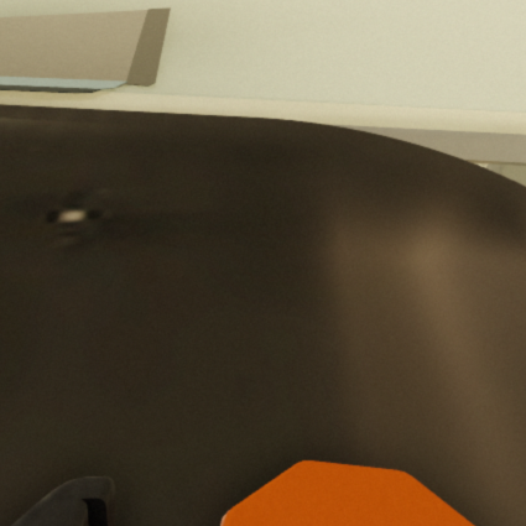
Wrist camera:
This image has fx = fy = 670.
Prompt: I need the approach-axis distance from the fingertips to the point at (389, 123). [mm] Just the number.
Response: 153

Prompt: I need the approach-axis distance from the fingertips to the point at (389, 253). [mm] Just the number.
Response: 77

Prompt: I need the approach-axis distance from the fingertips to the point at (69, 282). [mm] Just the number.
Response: 65

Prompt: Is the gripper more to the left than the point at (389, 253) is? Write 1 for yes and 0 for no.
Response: 1

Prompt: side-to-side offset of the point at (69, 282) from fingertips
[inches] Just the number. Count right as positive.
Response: -1.1

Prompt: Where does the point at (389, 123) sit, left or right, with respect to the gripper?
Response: right

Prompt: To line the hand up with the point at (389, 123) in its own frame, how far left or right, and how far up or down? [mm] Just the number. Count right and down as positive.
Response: (62, -30)

